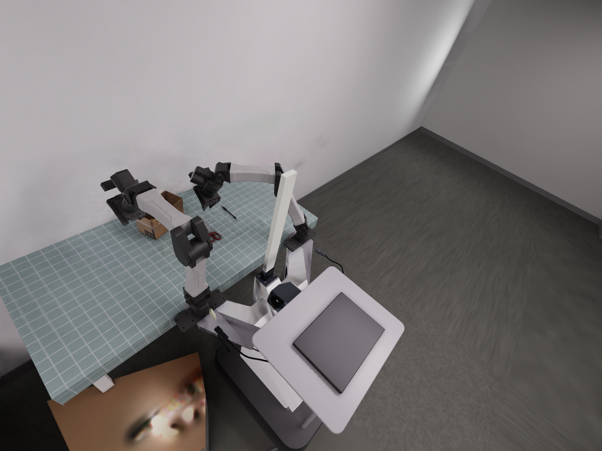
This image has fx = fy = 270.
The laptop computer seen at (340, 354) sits 39.0 inches from the camera.
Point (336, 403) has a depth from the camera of 35.3 inches.
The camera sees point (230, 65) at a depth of 49.9 inches.
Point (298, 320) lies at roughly 42.1 inches from the camera.
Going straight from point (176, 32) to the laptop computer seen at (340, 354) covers 53.2 inches.
